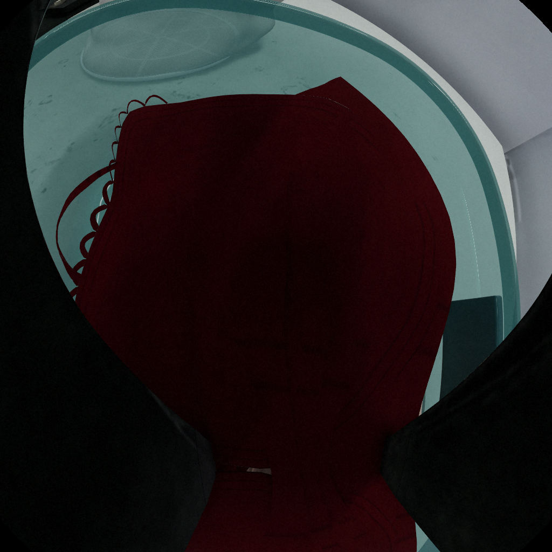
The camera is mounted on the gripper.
The photo places point (269, 527) at a depth of 2.1 inches.
Measured from the camera, point (218, 320) is 2.5 inches away.
From the camera's viewpoint, the farther of point (210, 315) and point (23, 165) is point (210, 315).
